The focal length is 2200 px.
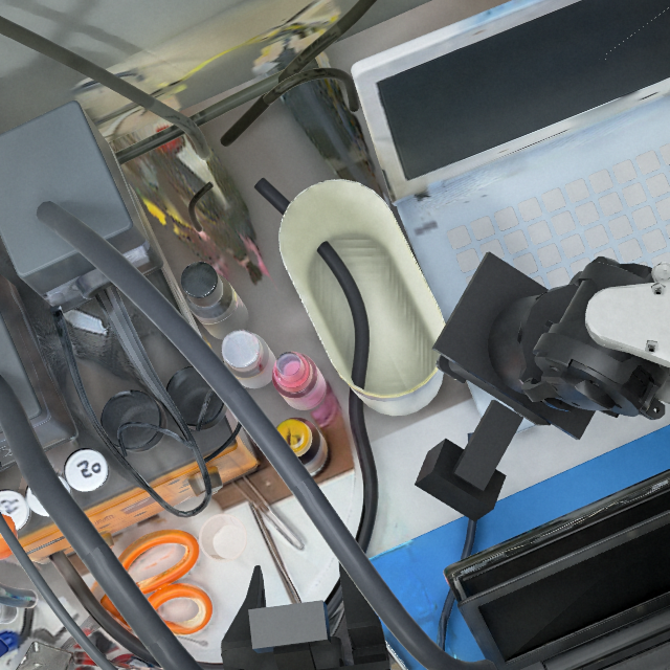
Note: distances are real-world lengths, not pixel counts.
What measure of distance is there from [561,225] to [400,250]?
0.146 m

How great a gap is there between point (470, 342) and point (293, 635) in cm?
19.4

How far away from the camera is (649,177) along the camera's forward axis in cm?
164.1

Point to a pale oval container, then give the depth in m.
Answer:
(386,252), 1.656 m

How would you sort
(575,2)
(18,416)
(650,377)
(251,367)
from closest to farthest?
(650,377), (18,416), (575,2), (251,367)

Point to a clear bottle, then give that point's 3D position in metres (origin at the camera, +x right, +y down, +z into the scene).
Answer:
(198, 280), at (-0.094, -0.038, 1.516)

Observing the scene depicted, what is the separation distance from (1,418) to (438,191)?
1.470 feet

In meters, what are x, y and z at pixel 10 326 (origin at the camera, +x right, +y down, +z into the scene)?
(-0.213, -0.006, 1.444)

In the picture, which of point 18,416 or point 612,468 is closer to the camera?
point 18,416

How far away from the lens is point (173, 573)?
1623 millimetres

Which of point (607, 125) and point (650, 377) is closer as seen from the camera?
point (650, 377)

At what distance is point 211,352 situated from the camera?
1.193 metres

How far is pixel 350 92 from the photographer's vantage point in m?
1.639

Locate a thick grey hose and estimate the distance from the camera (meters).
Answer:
[131,286], 1.236 meters

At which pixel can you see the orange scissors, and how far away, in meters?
(155,582), 1.623 meters

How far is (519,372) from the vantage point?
122.1 cm

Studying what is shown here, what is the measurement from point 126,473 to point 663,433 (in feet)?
1.308

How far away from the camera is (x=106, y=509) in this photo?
1524 mm

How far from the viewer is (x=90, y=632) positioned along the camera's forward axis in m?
1.628

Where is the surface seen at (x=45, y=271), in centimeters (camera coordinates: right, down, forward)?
(-18.8, -4.1, 142.8)

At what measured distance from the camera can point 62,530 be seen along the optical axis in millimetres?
1236
